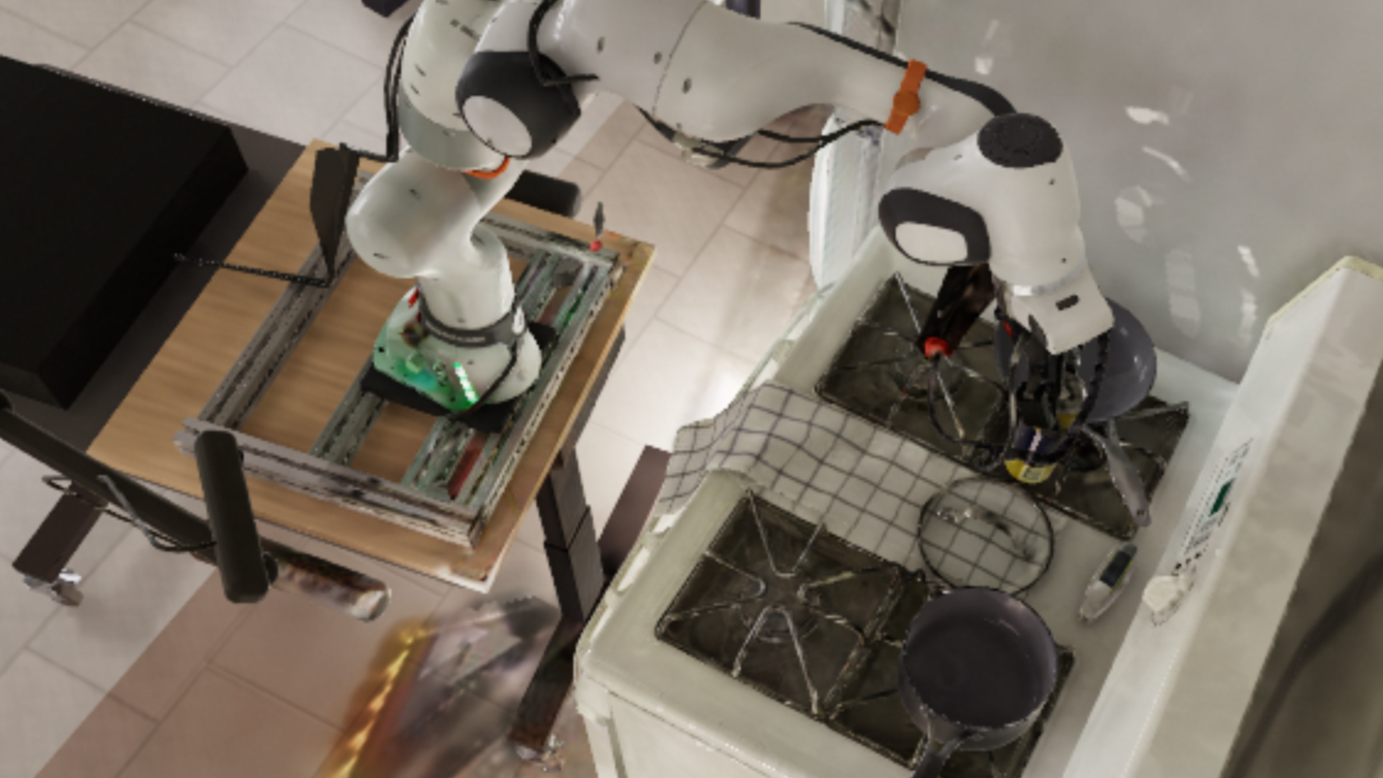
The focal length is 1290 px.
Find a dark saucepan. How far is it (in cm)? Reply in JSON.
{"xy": [963, 688], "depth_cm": 143.0}
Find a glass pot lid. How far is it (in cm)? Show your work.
Pixel: (985, 515)
Endpoints: (918, 526), (1055, 542)
Span in the image = sqrt((1055 - 918)^2 + (542 - 526)^2) = 138 px
Physical span: about 16.7 cm
Distance = focal length * physical span / span in the image = 1290 * 16.7 / 138 = 156.1 cm
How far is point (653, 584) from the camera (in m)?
1.49
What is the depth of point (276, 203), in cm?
193.9
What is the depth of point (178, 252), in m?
1.89
